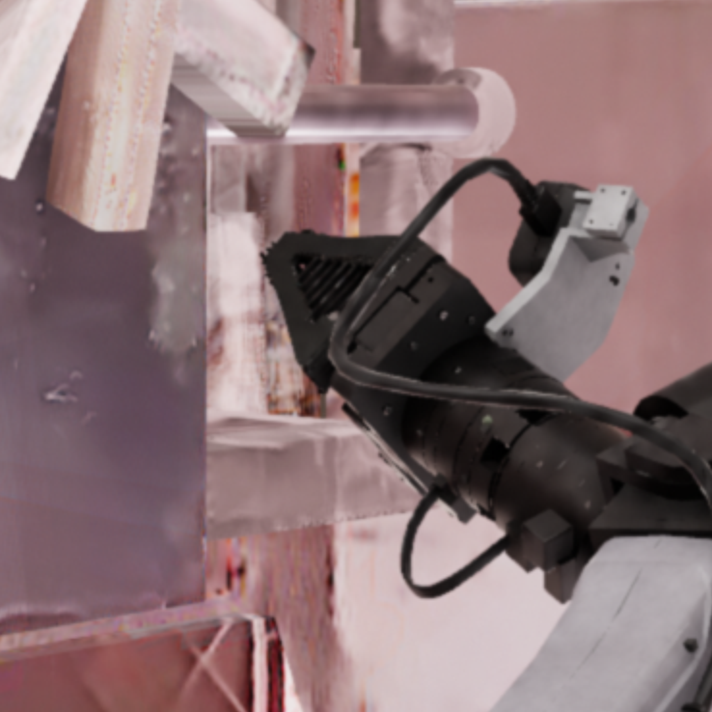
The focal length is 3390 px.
So how far away from us is the point at (695, 678) in this picture? A rough figure will do. roughly 111cm
What's the camera depth reading for the point at (350, 12)? A rough figure will do. roughly 209cm
What is the range offset of the point at (531, 22) behind the point at (491, 500)? A rough figure will do. roughly 123cm
